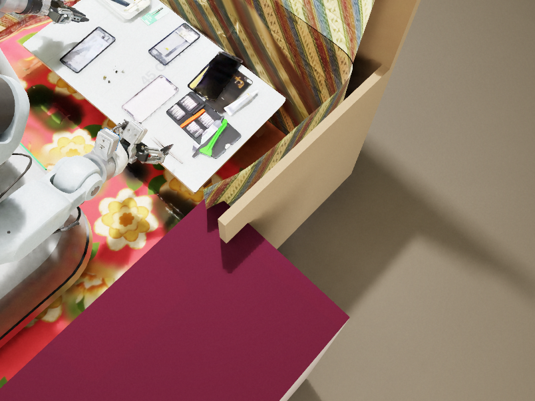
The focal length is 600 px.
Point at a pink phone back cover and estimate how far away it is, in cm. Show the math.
Location: (143, 108)
Opposite edges: (129, 115), (170, 81)
Span in pixels = sqrt((170 - 129)^2 + (115 - 81)^2) = 53 px
Real span: about 15.4 cm
Distance from the camera = focal length * real span / span in pixels = 600 * 15.4 / 53 = 174.3 cm
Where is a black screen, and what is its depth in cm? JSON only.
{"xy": [210, 90], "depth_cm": 170.4}
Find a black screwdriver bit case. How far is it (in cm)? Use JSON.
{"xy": [192, 101], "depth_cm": 168.7}
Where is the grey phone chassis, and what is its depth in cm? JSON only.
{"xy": [176, 45], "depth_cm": 176.9}
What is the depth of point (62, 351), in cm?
115.5
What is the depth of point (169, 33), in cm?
178.9
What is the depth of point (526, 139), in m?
2.04
